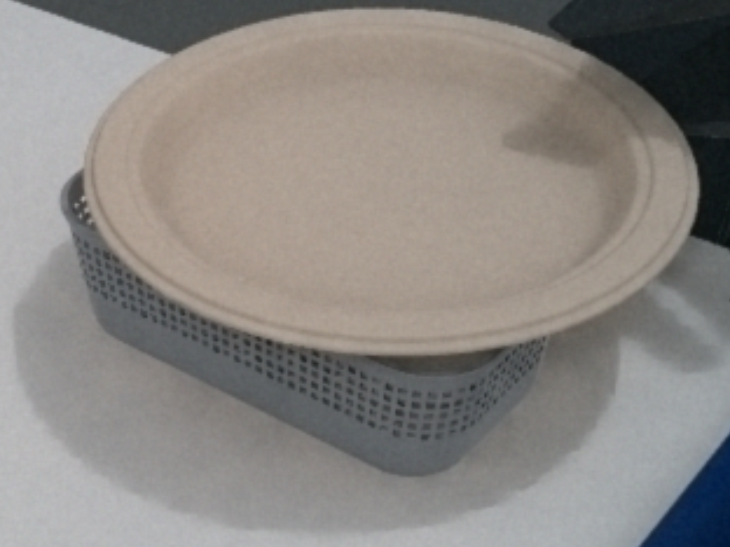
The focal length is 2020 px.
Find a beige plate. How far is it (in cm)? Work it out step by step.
Pixel: (361, 139)
Edges: (84, 182), (699, 182)
Span in pixels = 699 - 84 = 615 px
Actual span ≈ 22.3 cm
Distance = focal length × actual span / span in pixels = 2020 × 22.3 / 615 = 73.2 cm
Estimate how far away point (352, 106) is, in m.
0.818
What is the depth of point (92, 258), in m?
0.774
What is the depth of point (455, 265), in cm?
72.7
